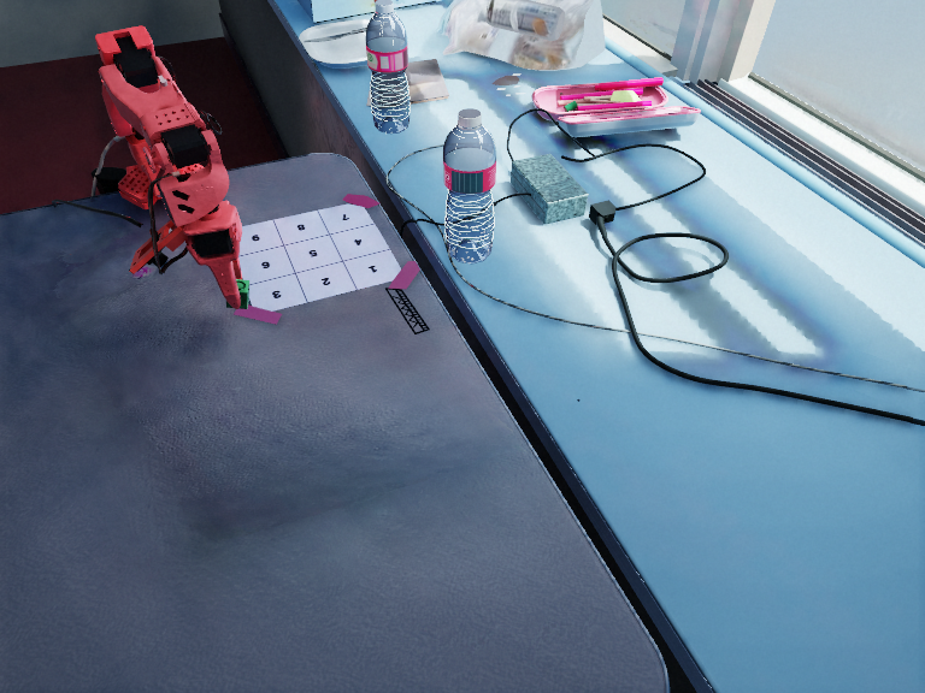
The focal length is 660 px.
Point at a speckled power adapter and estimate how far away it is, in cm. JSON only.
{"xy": [570, 196], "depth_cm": 92.2}
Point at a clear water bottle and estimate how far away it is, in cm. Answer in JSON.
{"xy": [392, 54], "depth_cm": 100.5}
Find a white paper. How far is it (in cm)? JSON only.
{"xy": [308, 250], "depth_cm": 82.5}
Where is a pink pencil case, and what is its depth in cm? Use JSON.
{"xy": [578, 128], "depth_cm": 105.2}
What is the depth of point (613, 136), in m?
1.118
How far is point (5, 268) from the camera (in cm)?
79.2
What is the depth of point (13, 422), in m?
0.636
